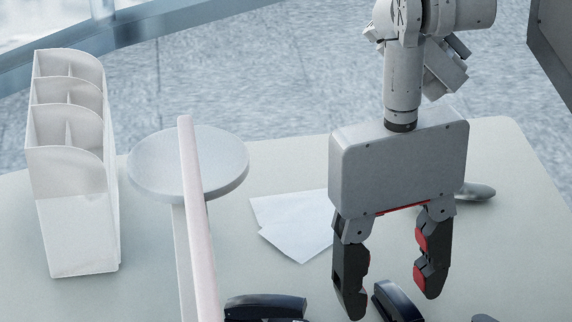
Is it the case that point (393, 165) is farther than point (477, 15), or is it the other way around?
point (393, 165)

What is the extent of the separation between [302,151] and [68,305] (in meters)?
0.520

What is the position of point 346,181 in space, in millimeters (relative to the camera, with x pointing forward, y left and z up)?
(1257, -74, -25)

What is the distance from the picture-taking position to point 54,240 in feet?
4.887

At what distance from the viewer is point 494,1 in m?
1.155

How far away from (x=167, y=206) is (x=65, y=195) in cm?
25.6

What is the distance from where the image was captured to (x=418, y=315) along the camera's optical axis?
1373 millimetres

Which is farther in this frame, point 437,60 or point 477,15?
point 437,60

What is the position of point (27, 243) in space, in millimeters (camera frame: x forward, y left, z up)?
(1601, 408, -130)

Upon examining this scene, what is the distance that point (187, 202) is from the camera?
1.151 meters

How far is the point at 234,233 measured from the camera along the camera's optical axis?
161.1 cm

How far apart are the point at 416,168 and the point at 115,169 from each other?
0.583m

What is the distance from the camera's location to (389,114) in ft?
4.081

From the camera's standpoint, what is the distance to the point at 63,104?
4.891 ft

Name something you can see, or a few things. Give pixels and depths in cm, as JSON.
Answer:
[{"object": "white desk organiser", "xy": [70, 217], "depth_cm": 147.0}, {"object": "dark stapler", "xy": [393, 304], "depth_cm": 139.6}, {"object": "white paper sheets", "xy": [298, 212], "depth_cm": 164.8}]

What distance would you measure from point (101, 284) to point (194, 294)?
28.4cm

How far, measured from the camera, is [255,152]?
1.794 meters

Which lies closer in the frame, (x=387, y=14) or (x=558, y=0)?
(x=558, y=0)
